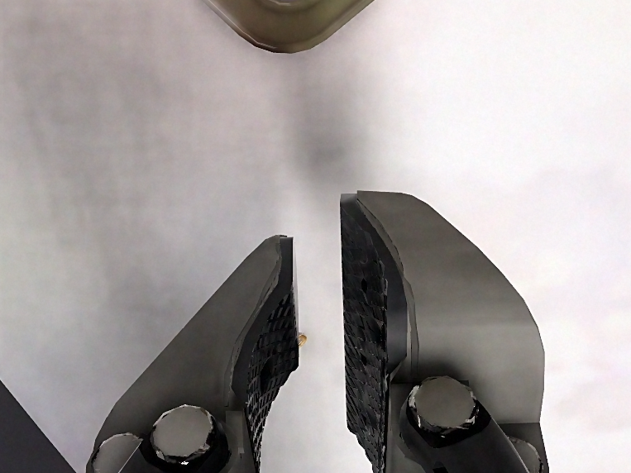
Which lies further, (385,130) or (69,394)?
(69,394)

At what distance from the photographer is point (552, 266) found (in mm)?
202

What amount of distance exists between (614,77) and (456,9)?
4.2 centimetres

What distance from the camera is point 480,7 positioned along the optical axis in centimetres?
14.6

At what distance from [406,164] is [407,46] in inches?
1.31

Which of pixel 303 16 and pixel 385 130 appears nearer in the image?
pixel 303 16

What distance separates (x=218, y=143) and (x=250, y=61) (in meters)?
0.025

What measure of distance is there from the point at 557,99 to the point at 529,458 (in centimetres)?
10.1

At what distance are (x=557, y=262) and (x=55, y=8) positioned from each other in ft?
0.487

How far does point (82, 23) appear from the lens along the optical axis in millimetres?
150

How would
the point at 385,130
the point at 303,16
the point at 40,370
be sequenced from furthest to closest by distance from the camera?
the point at 40,370
the point at 385,130
the point at 303,16

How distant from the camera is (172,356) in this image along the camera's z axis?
0.338ft

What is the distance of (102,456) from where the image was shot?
8.9 cm

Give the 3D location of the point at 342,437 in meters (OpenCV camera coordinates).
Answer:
(0.011, 0.079, 0.271)

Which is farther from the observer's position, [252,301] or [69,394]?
[69,394]

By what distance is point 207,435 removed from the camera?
8.3 cm

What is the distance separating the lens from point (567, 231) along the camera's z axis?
19.2cm

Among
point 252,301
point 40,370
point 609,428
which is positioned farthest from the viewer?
point 609,428

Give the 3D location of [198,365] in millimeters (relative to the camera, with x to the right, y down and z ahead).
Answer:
(-17, 19, 101)

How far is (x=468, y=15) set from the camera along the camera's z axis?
0.148 metres

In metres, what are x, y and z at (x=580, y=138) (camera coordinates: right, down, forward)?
(0.066, -0.024, 0.170)

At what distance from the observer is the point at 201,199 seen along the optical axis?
7.28 inches

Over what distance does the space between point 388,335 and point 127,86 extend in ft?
0.338
